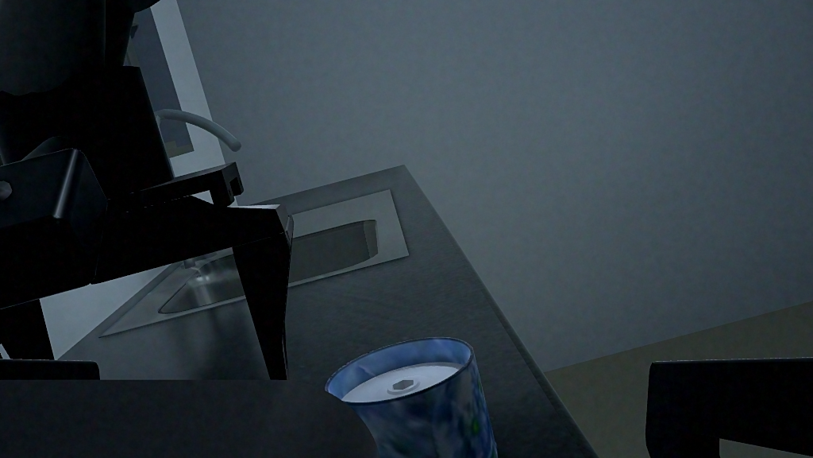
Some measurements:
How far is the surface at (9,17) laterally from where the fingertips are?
That's 12.6 cm left.
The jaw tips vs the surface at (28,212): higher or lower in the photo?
In the photo, the jaw tips appear lower than the surface at (28,212).
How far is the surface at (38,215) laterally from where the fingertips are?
That's 8.7 cm left.
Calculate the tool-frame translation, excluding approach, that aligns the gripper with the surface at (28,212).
Move 9.1 cm left and 1.9 cm up.
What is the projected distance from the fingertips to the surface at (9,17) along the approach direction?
Looks like 14.1 cm.
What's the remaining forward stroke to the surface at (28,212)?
7.2 cm ahead.
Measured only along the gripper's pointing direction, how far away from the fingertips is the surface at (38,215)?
Still 7.0 cm.
